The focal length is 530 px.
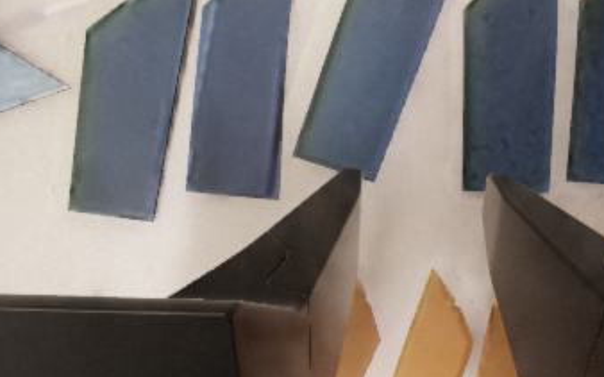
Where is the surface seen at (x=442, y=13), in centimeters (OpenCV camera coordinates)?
(3.6, -4.4, 12.8)

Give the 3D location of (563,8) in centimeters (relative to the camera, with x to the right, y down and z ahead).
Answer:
(6.6, -4.5, 12.2)

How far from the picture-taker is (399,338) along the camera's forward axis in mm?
139

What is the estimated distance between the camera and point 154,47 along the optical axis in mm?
141

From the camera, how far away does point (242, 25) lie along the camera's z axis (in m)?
0.14

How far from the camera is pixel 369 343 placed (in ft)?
0.46

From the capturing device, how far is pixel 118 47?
0.14 metres

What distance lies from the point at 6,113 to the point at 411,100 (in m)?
0.10

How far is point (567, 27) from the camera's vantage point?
0.12 m

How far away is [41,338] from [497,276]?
3.05 inches

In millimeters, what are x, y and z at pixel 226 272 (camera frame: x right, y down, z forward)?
(-8, 10, 68)

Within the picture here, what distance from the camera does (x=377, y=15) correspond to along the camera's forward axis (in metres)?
0.13

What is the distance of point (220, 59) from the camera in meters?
0.14

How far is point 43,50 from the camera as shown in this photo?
149 mm
